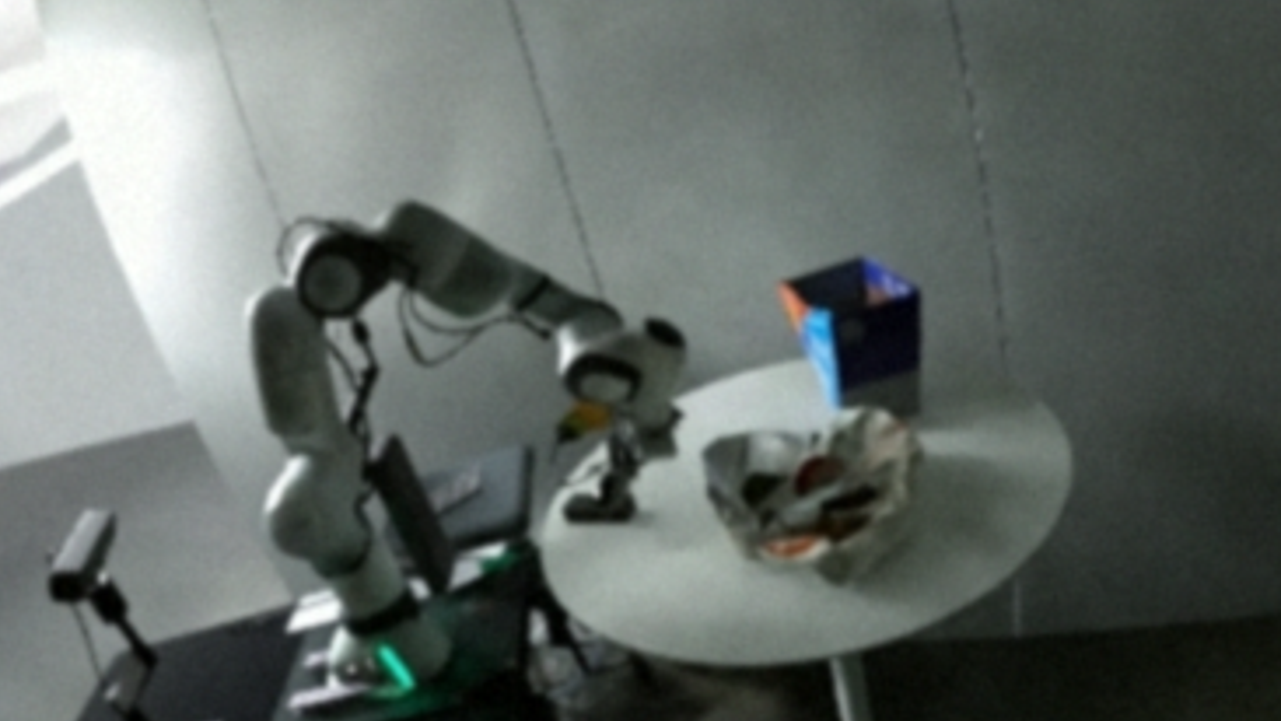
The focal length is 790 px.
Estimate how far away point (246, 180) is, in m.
2.10
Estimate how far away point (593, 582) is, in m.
1.19
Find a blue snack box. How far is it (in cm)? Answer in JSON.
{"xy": [876, 344], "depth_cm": 129.1}
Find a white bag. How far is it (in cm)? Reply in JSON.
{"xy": [873, 439], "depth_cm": 118.8}
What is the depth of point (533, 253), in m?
1.99
